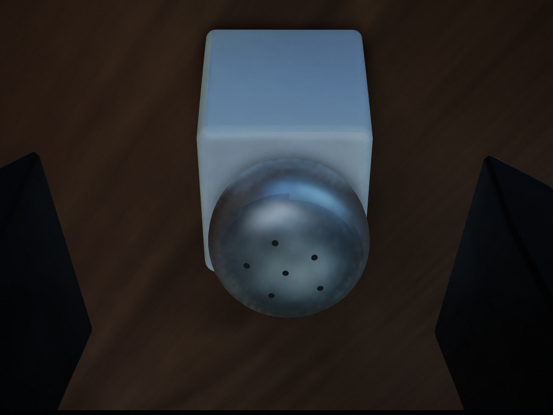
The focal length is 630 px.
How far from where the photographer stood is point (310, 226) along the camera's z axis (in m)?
0.089

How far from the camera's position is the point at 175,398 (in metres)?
0.208

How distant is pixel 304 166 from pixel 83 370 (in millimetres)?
139

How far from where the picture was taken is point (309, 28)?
149 millimetres

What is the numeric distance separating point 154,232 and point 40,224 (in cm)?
9.9

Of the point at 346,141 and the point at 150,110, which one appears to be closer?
the point at 346,141

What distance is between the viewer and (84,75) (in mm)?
155

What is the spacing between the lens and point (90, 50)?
0.498 feet

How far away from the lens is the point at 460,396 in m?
0.082

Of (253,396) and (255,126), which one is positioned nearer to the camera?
(255,126)

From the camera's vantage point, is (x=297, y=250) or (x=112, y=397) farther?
(x=112, y=397)

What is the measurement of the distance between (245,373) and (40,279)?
135 millimetres

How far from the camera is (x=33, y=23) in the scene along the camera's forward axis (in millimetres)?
149

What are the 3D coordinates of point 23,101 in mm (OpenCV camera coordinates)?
(-64, -27, 158)

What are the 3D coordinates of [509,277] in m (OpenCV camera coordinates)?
(0.025, 0.008, 0.067)

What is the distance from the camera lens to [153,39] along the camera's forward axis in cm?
15.0
